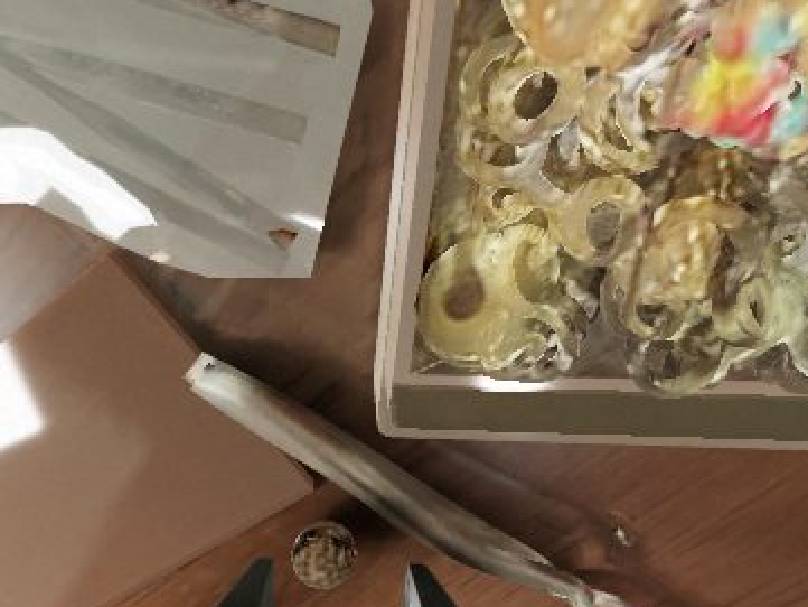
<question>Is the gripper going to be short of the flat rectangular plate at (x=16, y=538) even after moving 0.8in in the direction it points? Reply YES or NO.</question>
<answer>NO</answer>
